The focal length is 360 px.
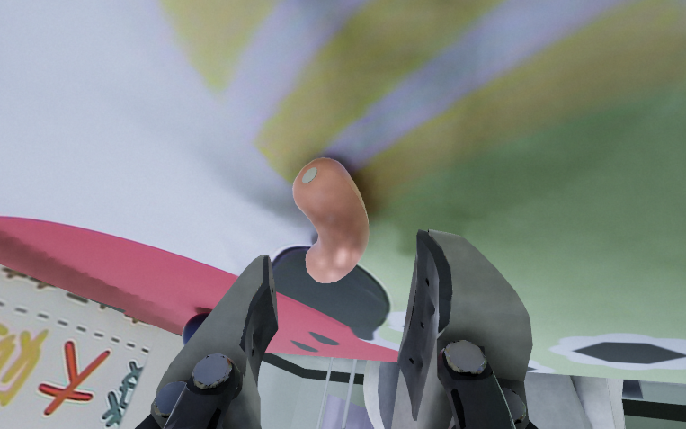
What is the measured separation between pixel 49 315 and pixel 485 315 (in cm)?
46.4

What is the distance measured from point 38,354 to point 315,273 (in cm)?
39.0

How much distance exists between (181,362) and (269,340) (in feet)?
0.100

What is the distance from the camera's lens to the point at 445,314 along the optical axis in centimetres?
7.8

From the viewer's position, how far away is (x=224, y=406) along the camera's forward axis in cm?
7.2

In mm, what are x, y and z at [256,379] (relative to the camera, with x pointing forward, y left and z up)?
(102, 24, -47)

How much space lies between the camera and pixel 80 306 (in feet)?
1.332

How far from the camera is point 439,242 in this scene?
8.9 centimetres

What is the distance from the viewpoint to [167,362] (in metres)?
0.479

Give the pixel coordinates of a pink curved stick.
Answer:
(331, 190)

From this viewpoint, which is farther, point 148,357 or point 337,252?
point 148,357

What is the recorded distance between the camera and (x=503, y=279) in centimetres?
8.0

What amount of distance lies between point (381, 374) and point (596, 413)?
0.202 meters

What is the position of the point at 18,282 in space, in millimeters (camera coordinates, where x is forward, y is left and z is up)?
(363, 325, -69)

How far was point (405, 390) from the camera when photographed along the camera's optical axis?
1.140 feet

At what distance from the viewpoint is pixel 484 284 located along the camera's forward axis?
0.260 ft

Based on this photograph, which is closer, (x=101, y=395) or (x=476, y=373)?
(x=476, y=373)
